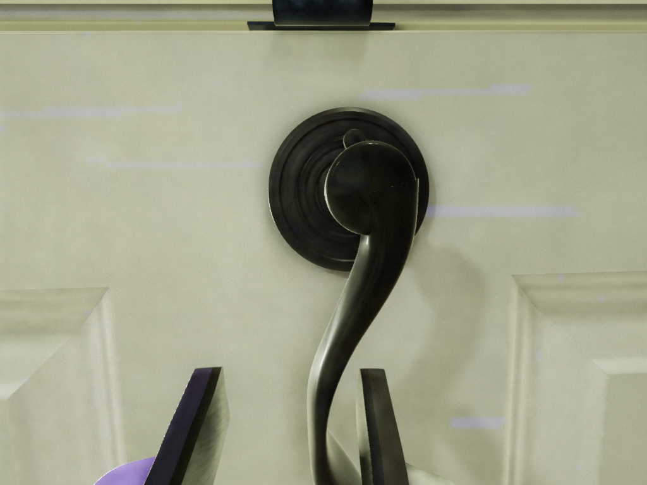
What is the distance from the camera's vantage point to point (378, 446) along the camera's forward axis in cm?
7.7

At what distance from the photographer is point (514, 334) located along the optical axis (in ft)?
0.530

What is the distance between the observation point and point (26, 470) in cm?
15.8

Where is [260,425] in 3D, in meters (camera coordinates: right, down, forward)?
(-0.028, 0.082, 0.158)

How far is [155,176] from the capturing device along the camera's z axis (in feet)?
0.467

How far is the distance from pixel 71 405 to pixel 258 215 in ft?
0.410

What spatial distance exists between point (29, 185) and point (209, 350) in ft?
0.320

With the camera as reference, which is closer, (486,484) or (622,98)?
(622,98)

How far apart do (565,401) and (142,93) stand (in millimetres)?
233

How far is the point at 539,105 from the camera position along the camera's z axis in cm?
14.6

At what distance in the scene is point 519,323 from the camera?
16.3 cm

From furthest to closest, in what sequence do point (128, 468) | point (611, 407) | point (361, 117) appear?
point (611, 407), point (361, 117), point (128, 468)

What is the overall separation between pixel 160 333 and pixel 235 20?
131 mm

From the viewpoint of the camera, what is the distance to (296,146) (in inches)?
5.40

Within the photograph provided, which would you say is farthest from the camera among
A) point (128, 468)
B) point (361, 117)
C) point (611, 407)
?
point (611, 407)

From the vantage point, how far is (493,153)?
0.147 metres

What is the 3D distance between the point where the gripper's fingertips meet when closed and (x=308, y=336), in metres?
0.050

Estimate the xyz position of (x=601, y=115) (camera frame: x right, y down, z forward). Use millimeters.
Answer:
(116, -53, 147)

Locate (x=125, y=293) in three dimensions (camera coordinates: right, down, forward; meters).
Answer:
(-0.083, 0.022, 0.148)

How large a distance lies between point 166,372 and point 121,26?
0.144m

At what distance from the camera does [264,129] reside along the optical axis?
0.465 feet

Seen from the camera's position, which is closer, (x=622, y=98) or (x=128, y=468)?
(x=128, y=468)

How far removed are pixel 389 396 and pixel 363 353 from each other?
6.7 centimetres

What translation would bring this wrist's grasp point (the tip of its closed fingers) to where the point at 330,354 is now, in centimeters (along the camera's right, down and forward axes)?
(1.1, -1.4, -0.8)

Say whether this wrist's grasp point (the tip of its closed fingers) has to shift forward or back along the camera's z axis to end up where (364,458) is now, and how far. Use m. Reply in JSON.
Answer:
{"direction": "back", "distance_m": 0.019}

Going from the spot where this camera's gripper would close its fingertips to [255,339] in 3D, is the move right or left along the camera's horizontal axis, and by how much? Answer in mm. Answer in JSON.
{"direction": "left", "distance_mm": 21}
